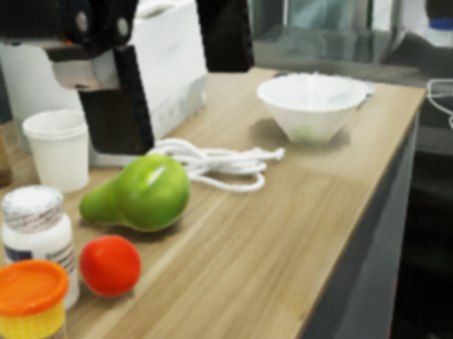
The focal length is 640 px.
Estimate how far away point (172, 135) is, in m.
0.745
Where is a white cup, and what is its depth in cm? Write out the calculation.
Location: (57, 128)
Edges: (51, 111), (71, 191)
Apparent size = √((71 − 51)² + (191 − 111)²) = 82 px
Real size ≈ 8.4 cm
Depth = focal length × real size / apparent size = 640 × 8.4 / 82 = 65.6 cm
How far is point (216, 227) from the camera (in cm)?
55.6
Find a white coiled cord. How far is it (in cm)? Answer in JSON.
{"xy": [197, 165], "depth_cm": 63.7}
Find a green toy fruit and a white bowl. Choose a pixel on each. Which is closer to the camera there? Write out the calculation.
Green toy fruit: pixel (146, 198), depth ≈ 51.3 cm
White bowl: pixel (294, 97), depth ≈ 76.5 cm
Compare the depths: 51.3 < 76.5
Answer: green toy fruit
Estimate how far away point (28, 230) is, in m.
0.415
